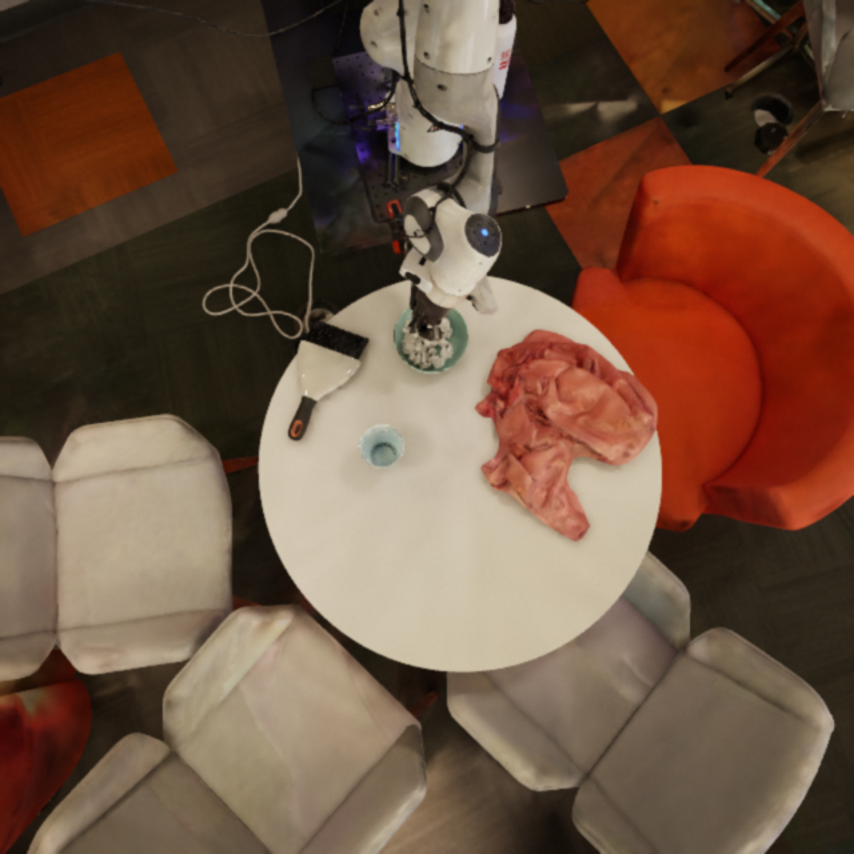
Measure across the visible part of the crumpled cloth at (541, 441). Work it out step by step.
Physical size ≈ 39.1 cm
Edge pixels: (507, 493), (601, 355)
Size in the image = sqrt((601 - 507)^2 + (493 - 355)^2) = 167 px
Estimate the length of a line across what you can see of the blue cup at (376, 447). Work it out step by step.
Physical size ≈ 9.5 cm
Edge pixels: (359, 447), (404, 447)
Size in the image = 404 - 359 = 45 px
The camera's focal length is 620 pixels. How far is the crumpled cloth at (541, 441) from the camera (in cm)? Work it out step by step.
Depth = focal length * physical size / size in the image = 620 * 39.1 / 167 = 145.2 cm
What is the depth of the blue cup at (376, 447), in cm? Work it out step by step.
Depth = focal length * physical size / size in the image = 620 * 9.5 / 45 = 130.9 cm
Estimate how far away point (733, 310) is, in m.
1.821
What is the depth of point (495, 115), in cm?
93.6
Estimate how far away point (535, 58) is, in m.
2.518
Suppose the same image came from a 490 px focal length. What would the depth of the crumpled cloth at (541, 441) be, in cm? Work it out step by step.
Depth = focal length * physical size / size in the image = 490 * 39.1 / 167 = 114.7 cm
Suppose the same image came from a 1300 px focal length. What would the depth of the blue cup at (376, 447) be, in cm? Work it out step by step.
Depth = focal length * physical size / size in the image = 1300 * 9.5 / 45 = 274.4 cm
